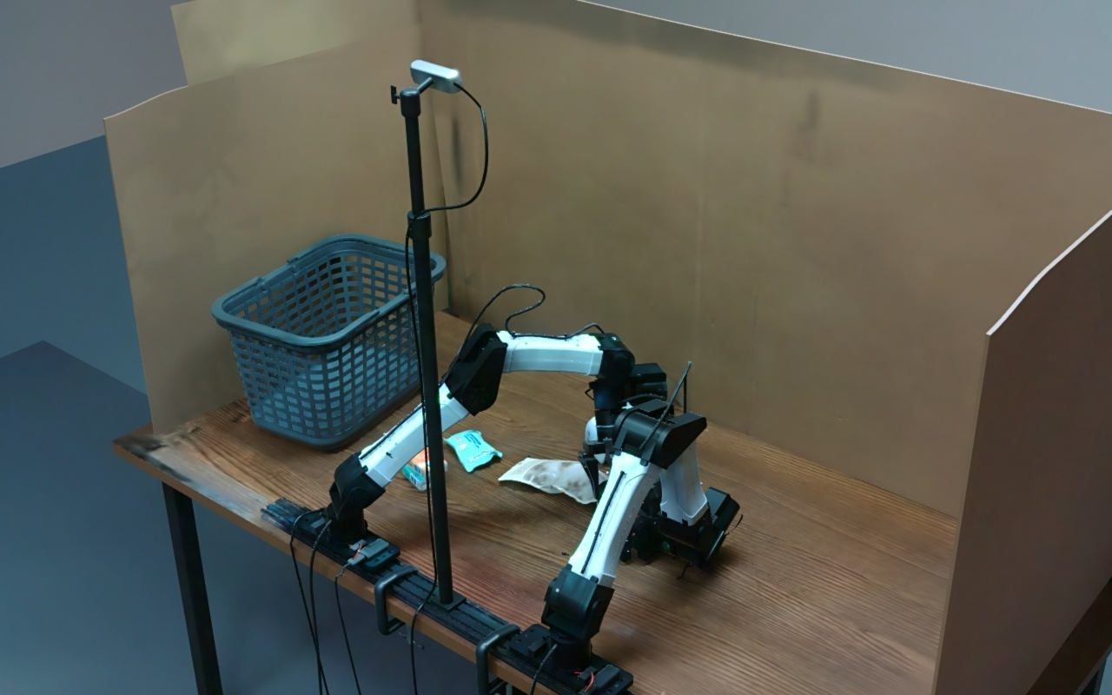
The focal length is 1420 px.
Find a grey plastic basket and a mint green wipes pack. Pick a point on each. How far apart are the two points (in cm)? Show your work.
Grey plastic basket: at (347, 373), depth ≈ 268.2 cm
Mint green wipes pack: at (469, 456), depth ≈ 272.0 cm
Gap in the image plane ≈ 27.9 cm
Depth gap = 272.0 - 268.2 = 3.8 cm
Distance = √(gap in the image plane² + depth gap²) = √(27.9² + 3.8²) = 28.2 cm
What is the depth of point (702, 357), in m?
2.797
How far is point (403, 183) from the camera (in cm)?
308.5
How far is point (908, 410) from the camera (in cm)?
252.8
